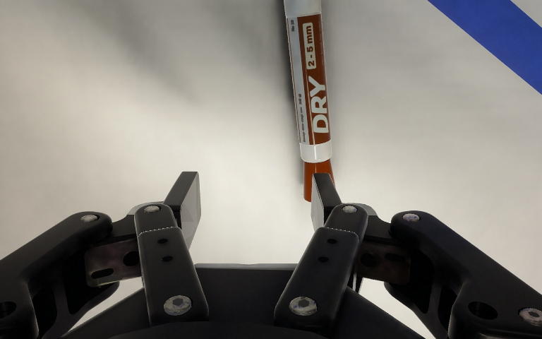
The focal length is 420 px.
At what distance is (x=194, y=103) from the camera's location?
0.234 m

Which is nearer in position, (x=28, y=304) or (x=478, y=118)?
(x=28, y=304)

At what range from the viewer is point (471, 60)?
0.224 meters

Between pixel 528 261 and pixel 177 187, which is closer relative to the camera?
pixel 177 187

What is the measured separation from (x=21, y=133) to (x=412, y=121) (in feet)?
0.727

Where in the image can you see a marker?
(310, 58)

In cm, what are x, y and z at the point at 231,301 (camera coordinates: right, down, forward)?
(-0.9, 3.0, 9.7)

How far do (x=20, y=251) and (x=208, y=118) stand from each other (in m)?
0.138

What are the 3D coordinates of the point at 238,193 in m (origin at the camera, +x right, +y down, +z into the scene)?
(-0.019, 0.015, 0.254)

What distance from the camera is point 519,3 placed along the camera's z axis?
0.702ft

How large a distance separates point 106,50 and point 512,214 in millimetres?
253

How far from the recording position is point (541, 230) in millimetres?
262

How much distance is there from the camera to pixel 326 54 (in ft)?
0.734

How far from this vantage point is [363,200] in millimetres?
255

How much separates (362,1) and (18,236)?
0.811 feet

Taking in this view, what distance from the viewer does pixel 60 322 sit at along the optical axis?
0.385ft

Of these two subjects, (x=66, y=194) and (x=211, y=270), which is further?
(x=66, y=194)

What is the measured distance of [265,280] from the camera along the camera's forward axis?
10.5cm
